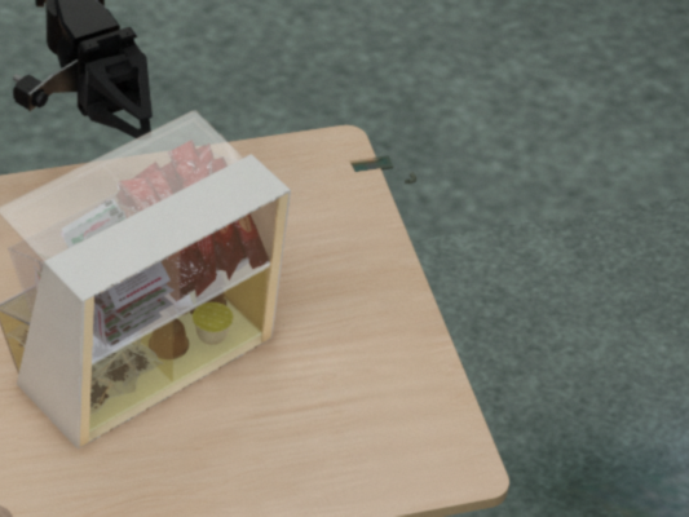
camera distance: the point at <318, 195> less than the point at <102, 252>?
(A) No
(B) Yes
A
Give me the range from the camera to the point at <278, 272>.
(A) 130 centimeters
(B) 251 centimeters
B
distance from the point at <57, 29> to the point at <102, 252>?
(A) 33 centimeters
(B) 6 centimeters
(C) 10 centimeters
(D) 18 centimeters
A
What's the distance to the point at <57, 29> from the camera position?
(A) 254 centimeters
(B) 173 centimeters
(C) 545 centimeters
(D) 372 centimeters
A
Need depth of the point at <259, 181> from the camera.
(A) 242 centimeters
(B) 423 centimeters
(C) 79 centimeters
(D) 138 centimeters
A
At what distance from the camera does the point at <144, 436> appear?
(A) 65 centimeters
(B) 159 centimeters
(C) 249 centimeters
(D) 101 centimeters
C
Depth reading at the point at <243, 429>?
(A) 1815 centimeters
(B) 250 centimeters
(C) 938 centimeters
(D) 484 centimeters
B
